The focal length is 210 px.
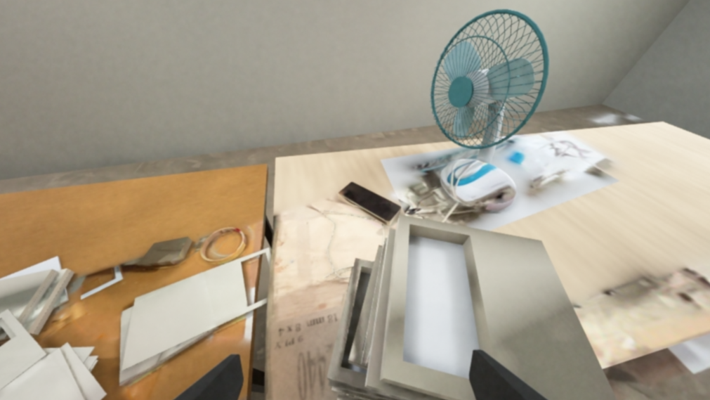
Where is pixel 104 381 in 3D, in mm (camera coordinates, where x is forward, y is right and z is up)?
(319, -378, -275)

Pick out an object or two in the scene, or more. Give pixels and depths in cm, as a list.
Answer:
- flat board (178, 302): 38.6 cm
- black rectangular slab (361, 195): 55.2 cm
- shallow box (374, 368): 13.0 cm

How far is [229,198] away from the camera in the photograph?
58.9 centimetres

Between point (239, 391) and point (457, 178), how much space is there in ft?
2.01

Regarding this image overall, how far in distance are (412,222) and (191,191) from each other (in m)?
0.67

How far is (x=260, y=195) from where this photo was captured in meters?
0.60

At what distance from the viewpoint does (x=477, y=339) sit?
0.458 ft

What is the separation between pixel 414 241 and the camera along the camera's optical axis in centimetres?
19.2

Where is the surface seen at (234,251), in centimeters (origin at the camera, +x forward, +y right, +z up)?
(47.6, -27.0, -11.8)

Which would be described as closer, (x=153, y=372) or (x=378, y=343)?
(x=378, y=343)

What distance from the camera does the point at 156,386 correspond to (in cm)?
31.6

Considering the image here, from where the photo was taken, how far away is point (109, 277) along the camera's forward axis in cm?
42.9

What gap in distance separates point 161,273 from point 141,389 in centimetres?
19.7

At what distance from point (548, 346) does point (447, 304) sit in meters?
0.06

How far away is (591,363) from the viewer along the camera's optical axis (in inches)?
4.69

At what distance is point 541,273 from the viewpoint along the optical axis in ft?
0.51

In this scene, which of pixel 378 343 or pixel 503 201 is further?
pixel 503 201
